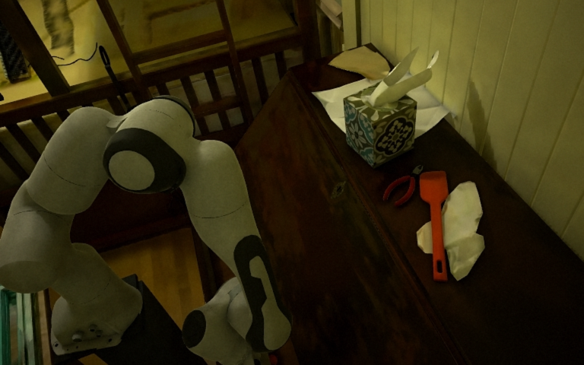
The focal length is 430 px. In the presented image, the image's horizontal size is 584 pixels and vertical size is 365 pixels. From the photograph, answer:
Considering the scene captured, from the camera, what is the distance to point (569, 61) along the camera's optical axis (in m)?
0.66

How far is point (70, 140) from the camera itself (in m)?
0.67

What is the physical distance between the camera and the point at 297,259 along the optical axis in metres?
1.01

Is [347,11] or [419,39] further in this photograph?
[347,11]

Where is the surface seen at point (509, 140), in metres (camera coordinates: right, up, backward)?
(0.435, 0.085, -0.858)

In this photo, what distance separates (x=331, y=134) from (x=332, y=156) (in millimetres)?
72

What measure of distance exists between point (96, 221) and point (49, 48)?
2.989 feet

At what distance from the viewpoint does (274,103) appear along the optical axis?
4.206 ft

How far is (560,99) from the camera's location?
698 mm

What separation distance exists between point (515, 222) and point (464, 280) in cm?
16.8

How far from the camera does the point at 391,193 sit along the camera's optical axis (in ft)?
2.95

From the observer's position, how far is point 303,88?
3.954ft

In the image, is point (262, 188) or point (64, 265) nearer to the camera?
point (64, 265)

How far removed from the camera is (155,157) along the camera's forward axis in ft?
2.03

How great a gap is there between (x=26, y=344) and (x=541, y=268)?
1.16 meters

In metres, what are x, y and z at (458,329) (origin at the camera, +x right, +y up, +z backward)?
(0.268, -0.236, -0.686)

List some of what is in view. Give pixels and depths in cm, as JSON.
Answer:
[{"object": "orange spatula", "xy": [435, 195], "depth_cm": 86.4}, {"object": "beige paper", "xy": [357, 61], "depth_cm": 124.9}, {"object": "patterned tissue box", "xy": [374, 142], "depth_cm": 89.3}, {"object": "crumpled white tissue", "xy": [459, 218], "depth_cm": 82.6}]

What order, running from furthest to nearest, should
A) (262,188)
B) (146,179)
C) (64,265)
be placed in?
(262,188) > (64,265) > (146,179)
